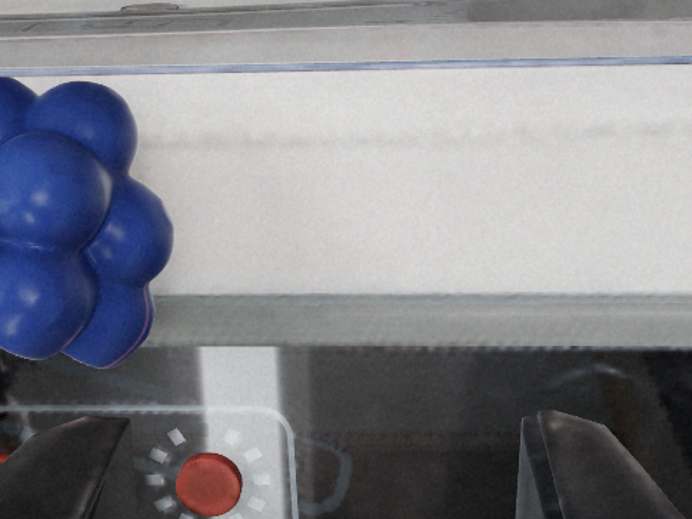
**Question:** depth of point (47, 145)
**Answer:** Depth: 18.3 centimeters.

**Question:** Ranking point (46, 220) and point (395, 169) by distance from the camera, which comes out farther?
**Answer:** Point (395, 169) lies farther out.

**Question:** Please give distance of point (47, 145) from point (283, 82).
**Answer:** Somewhere around 4.6 centimeters.

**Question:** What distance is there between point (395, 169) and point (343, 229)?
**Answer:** My estimate is 1.4 centimeters.

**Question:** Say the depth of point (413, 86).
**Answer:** Looks like 21.3 centimeters.

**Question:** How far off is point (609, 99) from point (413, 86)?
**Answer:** I get 3.2 centimeters.

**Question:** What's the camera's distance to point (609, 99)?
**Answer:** It's roughly 21.3 centimeters from the lens.

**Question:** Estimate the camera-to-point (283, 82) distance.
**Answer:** Maybe 21.4 centimeters.

